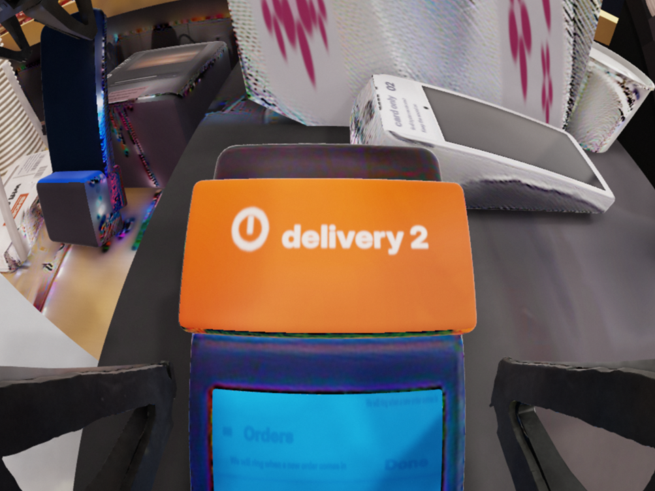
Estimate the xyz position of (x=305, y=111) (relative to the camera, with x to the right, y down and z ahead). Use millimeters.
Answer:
(-15, -92, 220)

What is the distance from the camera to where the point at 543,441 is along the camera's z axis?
60 mm

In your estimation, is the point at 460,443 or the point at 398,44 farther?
the point at 398,44

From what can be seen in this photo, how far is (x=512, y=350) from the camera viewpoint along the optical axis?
131 mm

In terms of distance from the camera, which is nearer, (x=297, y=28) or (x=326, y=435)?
(x=326, y=435)

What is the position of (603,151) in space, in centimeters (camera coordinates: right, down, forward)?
(25.9, -8.8, 23.5)

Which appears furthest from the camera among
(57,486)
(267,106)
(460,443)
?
(267,106)

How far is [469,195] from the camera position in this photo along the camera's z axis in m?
0.166

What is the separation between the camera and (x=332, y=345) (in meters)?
0.088

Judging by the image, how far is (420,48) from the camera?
17.3cm

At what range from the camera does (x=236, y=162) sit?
10.8cm

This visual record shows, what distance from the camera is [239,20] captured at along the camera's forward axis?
15.9 cm

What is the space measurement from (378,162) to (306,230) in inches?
1.45

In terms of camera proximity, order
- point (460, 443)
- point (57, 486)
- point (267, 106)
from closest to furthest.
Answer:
point (460, 443), point (57, 486), point (267, 106)

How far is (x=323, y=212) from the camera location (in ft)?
0.300

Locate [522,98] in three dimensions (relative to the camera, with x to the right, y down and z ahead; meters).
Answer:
(0.137, -0.104, 0.196)

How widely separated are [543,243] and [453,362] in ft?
0.413

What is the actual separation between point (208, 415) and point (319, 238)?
0.057 metres

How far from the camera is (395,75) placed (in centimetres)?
19.2

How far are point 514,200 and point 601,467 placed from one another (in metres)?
0.145

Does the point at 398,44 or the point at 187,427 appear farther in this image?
the point at 398,44

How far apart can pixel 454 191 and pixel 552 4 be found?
160 millimetres

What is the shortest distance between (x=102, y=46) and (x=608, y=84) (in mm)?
422
